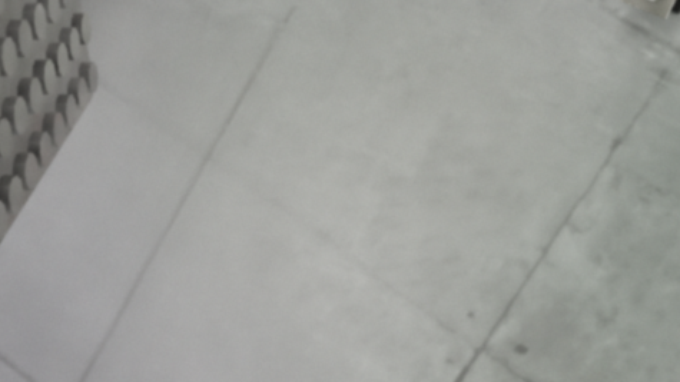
Prompt: Given 70 inches, is the point at <404, 159> nearer the camera than that?
Response: yes

Prompt: Given 31 inches, is the point at <574, 211> nearer the camera than that?
Response: no

Prompt: Given 20 inches, is the point at <604, 268> nearer the camera than that?
Response: no

Prompt: Given 35 inches, is the point at <490, 25> nearer the camera than that?
Response: no

Prompt: Given 40 inches, is the point at <132, 338> nearer the camera than that?
Response: no

Prompt: Given 83 inches, is the point at <365, 226> nearer the camera than that?
Response: yes

Prompt: What's the 3D distance the point at <404, 159> to the point at <234, 129>? A rough figure will do. Use a full sentence.
Response: The distance from the point at <404, 159> to the point at <234, 129> is 8 inches.

Prompt: camera to the point at <234, 129> distance pls
A rough figure will do. Use a full sentence.
Response: Measured from the camera, the point at <234, 129> is 48 inches away.

